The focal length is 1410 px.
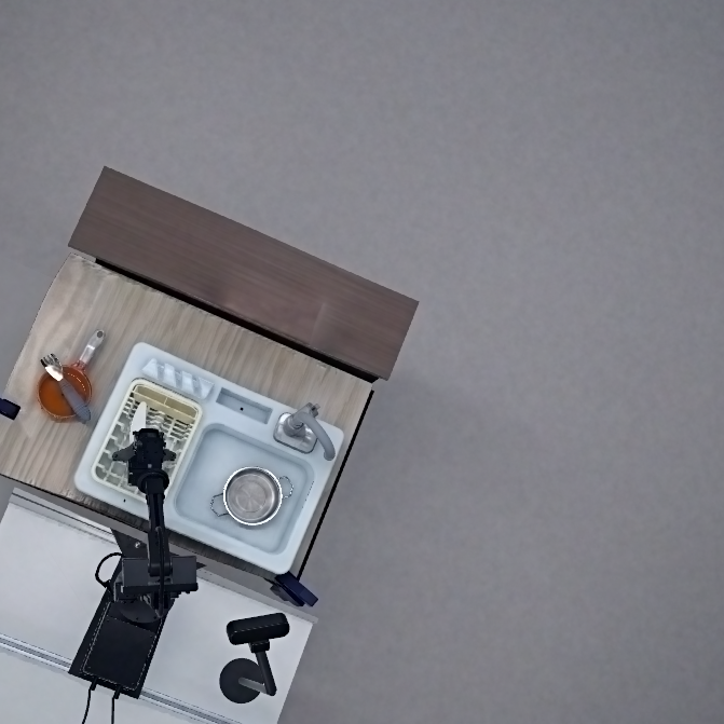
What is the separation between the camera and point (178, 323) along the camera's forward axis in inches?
97.55

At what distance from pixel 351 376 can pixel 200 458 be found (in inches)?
12.40

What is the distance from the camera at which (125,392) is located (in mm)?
2353

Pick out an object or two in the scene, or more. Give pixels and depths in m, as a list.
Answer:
- metal pan (248, 500): 2.421 m
- yellow dish rack (161, 404): 2.356 m
- blue handled utensil (66, 391): 2.381 m
- toy sink (214, 450): 2.425 m

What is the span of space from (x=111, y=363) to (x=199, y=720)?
625 millimetres

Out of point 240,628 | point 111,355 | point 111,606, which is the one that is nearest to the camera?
point 240,628

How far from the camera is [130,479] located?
212.1 centimetres

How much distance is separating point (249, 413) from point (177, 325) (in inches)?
8.18

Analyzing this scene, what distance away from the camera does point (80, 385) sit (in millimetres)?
2420

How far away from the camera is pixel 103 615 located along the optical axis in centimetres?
231.2

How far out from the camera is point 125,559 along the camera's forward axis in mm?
1967

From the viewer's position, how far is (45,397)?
239.9 cm

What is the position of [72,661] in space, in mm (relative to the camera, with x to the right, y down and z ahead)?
(-476, 493, 2311)

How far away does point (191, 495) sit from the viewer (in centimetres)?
240.3

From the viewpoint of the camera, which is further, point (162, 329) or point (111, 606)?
point (162, 329)

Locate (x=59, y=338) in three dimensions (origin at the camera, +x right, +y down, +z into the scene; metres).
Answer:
(-0.522, -0.041, 2.430)
